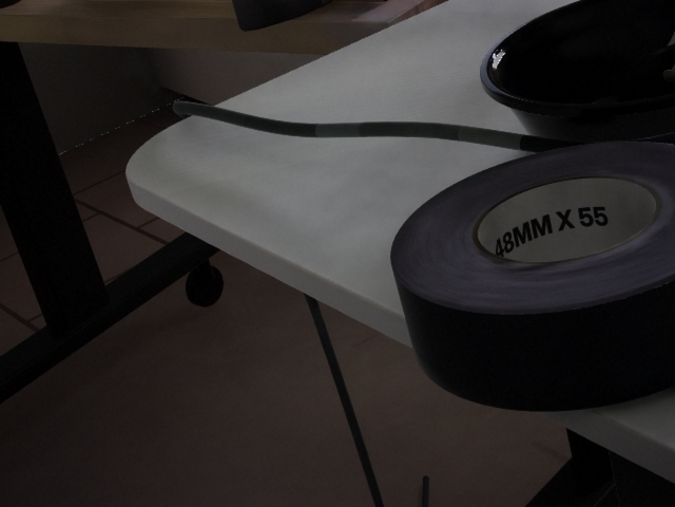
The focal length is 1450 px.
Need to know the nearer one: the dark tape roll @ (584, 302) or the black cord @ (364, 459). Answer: The dark tape roll
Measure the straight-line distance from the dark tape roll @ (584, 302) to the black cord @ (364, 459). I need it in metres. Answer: Around 0.786 m
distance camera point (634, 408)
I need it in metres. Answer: Around 0.568 m
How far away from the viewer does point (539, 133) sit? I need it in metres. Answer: Around 0.755 m
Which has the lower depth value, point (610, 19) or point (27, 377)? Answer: Point (610, 19)
